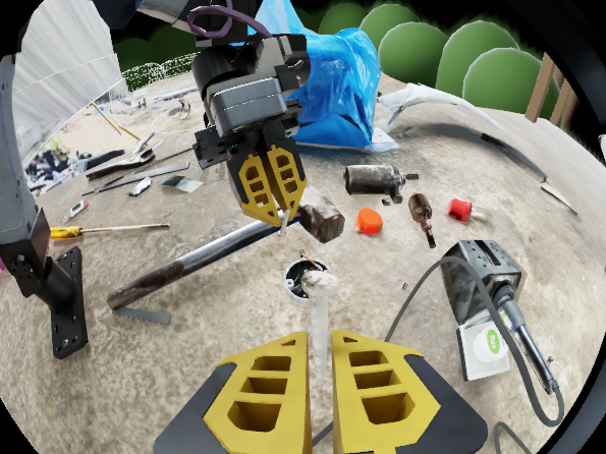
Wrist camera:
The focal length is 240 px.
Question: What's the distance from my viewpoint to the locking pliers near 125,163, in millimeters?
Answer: Around 476 mm.

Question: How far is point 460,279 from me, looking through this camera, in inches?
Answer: Around 9.6 in.

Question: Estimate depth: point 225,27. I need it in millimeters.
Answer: Around 139 mm.

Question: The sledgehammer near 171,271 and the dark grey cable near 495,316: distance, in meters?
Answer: Around 0.325 m.

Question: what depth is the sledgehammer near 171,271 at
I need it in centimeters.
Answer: Around 26.4 cm.

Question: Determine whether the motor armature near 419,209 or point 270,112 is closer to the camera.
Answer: Point 270,112.

